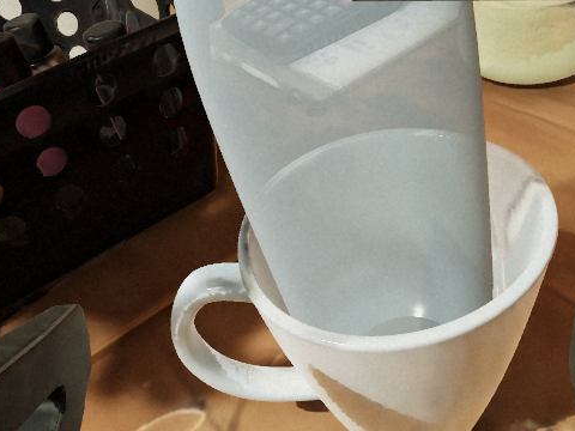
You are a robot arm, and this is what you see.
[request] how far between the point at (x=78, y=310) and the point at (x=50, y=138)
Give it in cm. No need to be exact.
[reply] About 18 cm
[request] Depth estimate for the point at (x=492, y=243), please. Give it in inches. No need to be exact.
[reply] About 7 in
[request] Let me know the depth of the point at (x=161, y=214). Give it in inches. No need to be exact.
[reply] About 13 in
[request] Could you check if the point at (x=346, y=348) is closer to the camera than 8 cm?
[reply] No
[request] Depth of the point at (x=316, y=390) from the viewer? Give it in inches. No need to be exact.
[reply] About 7 in
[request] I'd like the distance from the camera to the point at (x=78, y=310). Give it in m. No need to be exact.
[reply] About 0.10 m
